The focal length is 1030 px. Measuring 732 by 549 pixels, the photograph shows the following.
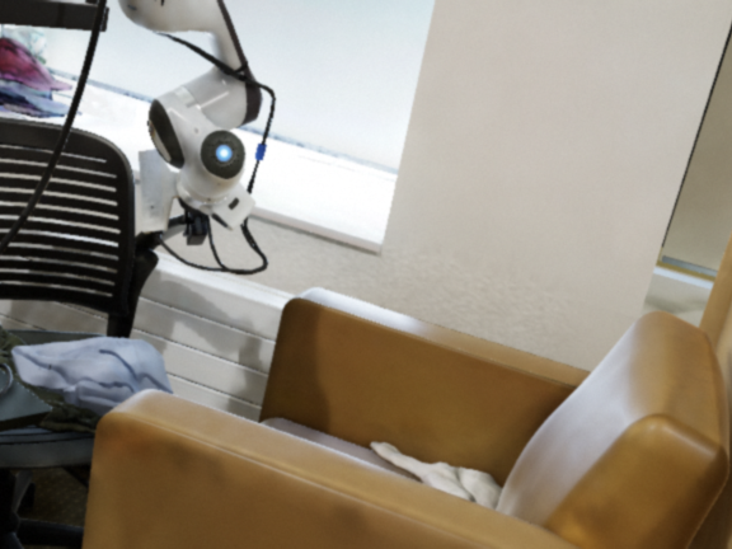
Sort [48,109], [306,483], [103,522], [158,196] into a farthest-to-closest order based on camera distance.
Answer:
[48,109], [158,196], [103,522], [306,483]

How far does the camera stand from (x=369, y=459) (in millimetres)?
1916

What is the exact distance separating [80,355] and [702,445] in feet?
3.664

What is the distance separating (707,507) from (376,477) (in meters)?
0.398

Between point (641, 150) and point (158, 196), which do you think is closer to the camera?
point (158, 196)

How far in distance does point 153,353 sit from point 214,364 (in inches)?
12.97

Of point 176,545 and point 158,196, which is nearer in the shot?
point 176,545

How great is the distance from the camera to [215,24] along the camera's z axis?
1.459 metres

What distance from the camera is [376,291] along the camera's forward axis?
219.0 cm

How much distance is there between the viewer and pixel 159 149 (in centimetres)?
157.4

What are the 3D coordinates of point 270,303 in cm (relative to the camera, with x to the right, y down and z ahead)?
(-19.9, 5.9, 213.9)

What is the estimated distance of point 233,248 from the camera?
2.265 metres

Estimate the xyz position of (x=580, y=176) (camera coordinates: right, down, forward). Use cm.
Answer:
(41.5, -19.1, 201.9)

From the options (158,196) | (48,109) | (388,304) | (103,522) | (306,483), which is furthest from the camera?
(48,109)

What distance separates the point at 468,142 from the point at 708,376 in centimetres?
76.7

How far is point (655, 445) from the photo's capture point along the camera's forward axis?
4.038ft

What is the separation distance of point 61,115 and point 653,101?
145.3 centimetres

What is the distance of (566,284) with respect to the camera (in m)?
2.071

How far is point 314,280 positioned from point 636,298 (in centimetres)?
66.7

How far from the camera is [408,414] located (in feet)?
6.329

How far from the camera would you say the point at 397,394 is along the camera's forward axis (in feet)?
6.326

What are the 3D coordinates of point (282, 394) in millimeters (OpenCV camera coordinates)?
(-162, 233, 2002)

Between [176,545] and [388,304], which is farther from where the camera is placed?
[388,304]
